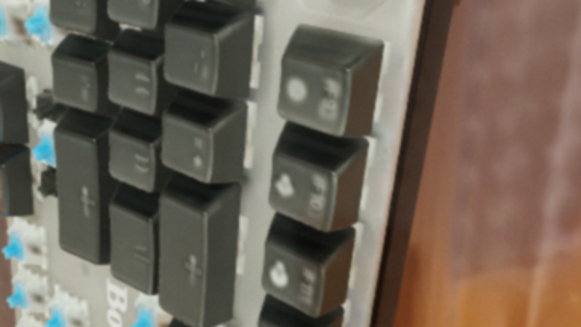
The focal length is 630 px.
Compared with the spot at [388, 194], the spot at [47, 124] is farther from the lens by 0.049 m.
The distance from the camera to the spot at [235, 185] is 0.141 m.
The scene depth at the spot at [129, 164] is 0.147 m.
The vector from the spot at [129, 164] to the spot at [388, 194] has a length of 0.061 m.
The nearer to the camera, of the spot at [259, 41] and the spot at [76, 111], is the spot at [259, 41].
